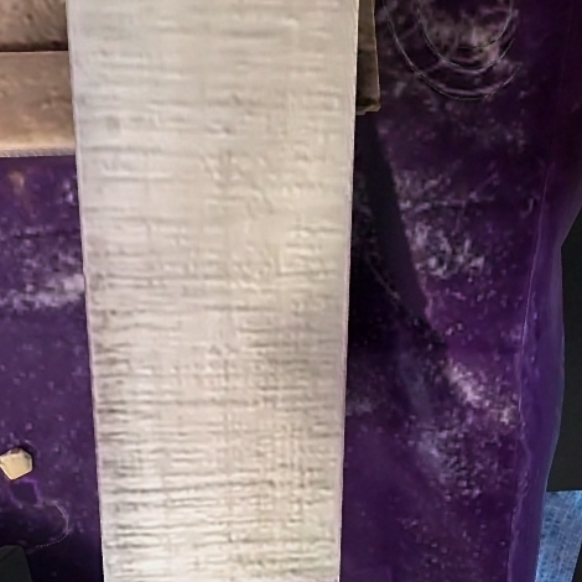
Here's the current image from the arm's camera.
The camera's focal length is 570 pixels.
Input: At what distance from the camera does the pale wooden board at (221, 159) appear (mm)? Digits only.
Output: 152
Input: Work out how far the surface at (235, 245) is from the pale wooden board at (221, 159). Use mm. Digits only.
Output: 22
Input: How far back from the lens is the surface at (14, 135) (mm)? Digits only.
Output: 163
Input: how far is it the surface at (14, 135) to the surface at (121, 332)
Use mm. Digits only.
Output: 60
Input: I'd like to know the distance between the surface at (126, 32) and the surface at (253, 191). Use mm. Digits only.
Output: 48
Input: How far are the surface at (190, 147) and the surface at (222, 325) from each other (mm)? Digits only.
Output: 46
Input: I need to know if the surface at (121, 332) is closer than 100 mm to the camera. (Y/N)
Output: N
